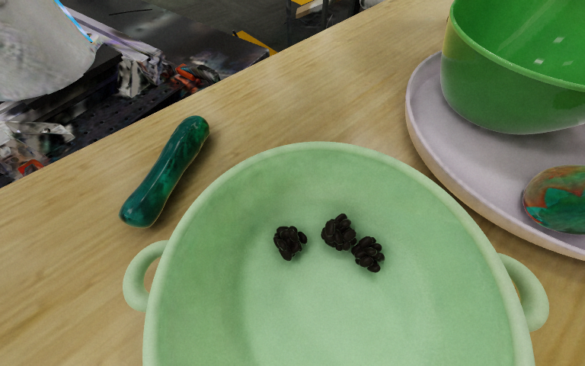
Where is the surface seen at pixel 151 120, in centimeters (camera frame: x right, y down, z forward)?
(-14.9, -6.6, 21.8)

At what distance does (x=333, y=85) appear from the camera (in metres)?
0.24

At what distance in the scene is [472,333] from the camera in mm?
96

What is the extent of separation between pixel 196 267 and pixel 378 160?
0.12m

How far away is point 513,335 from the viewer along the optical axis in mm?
79

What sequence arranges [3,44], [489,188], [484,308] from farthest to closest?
1. [3,44]
2. [489,188]
3. [484,308]

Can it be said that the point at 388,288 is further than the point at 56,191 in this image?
No

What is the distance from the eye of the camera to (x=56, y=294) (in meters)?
0.14

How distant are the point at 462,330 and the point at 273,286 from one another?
0.10 m

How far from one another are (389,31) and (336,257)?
1.064ft

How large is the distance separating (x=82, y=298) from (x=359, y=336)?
0.590 feet

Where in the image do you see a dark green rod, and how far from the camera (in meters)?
(151, 203), 0.149 meters

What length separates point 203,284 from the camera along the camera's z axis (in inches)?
4.73

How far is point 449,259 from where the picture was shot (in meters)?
0.11

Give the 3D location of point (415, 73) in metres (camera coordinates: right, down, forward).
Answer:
(0.124, -0.110, 0.208)

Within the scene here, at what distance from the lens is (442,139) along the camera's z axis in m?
0.19

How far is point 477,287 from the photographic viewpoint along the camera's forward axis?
99 millimetres

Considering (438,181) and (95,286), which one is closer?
(95,286)
